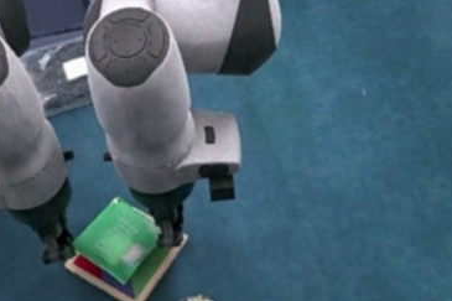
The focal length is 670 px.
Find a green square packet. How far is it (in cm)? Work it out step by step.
Location: (117, 255)
Edge pixels: (97, 265), (140, 213)
Span in the image = sqrt((140 - 97)**2 + (265 - 213)**2) = 67 px
Physical span ~ 9.1 cm
Depth = focal length * physical span / span in the image = 670 * 9.1 / 67 = 91.0 cm
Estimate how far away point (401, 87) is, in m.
0.945
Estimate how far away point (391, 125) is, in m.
0.918
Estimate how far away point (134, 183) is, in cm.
67.8
